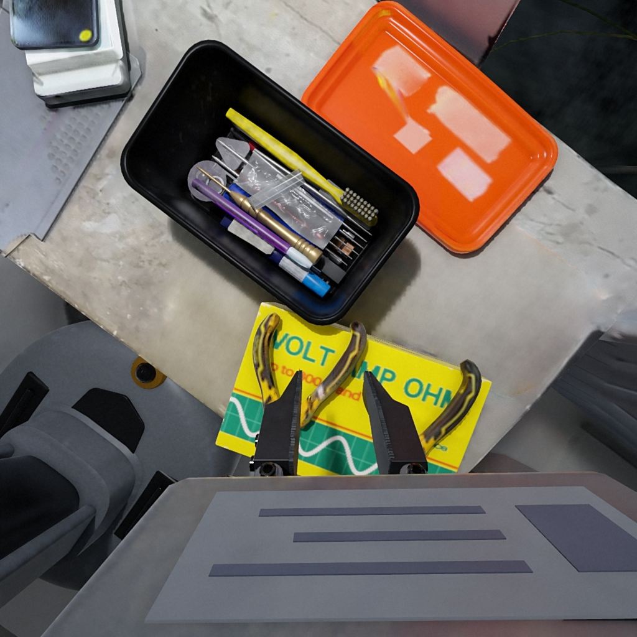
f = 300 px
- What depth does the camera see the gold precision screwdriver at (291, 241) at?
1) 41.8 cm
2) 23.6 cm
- 2)
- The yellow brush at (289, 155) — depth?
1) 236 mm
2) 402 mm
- 1)
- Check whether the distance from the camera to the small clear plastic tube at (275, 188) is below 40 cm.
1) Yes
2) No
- 1)
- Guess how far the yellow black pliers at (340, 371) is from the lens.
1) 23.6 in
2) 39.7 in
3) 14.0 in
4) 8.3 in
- 4)
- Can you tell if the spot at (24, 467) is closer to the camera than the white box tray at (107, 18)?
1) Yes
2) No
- 2)
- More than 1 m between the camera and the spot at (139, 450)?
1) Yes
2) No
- 2)
